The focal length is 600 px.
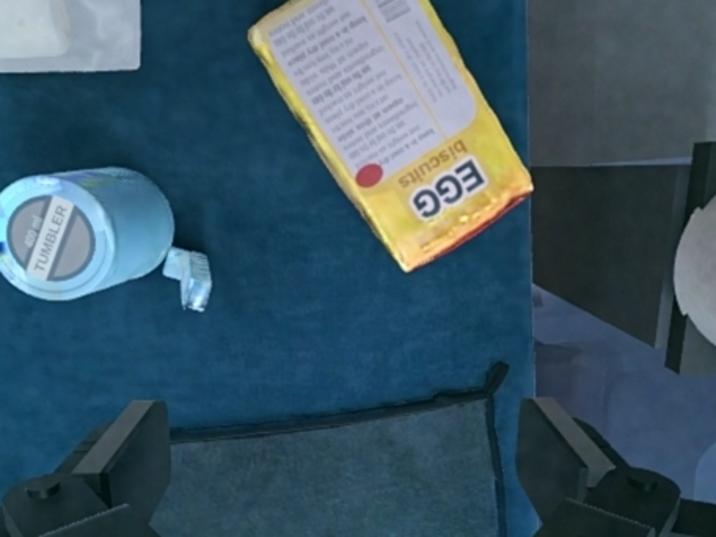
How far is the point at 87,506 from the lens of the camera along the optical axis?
9.2cm

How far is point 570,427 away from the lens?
0.124 m

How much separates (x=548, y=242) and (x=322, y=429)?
37.4 cm

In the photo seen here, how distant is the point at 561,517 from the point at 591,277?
0.538 metres

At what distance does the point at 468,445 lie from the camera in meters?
0.462

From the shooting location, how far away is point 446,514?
0.470m

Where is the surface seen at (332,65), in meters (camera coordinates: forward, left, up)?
(0.362, 0.015, 0.117)

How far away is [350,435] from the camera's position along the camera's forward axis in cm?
45.4

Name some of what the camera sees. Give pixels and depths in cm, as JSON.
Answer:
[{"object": "light blue cup", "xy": [52, 212], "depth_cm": 32.2}]

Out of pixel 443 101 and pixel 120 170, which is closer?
pixel 443 101

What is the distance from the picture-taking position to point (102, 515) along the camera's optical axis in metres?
0.082

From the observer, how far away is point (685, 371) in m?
0.450

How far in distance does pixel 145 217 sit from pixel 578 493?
12.79 inches

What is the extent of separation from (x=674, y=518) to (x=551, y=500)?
29mm

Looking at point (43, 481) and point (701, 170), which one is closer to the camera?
point (43, 481)

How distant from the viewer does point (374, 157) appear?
371 millimetres

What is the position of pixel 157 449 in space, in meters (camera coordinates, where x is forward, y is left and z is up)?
(0.134, 0.045, -0.041)

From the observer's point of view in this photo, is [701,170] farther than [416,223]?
Yes
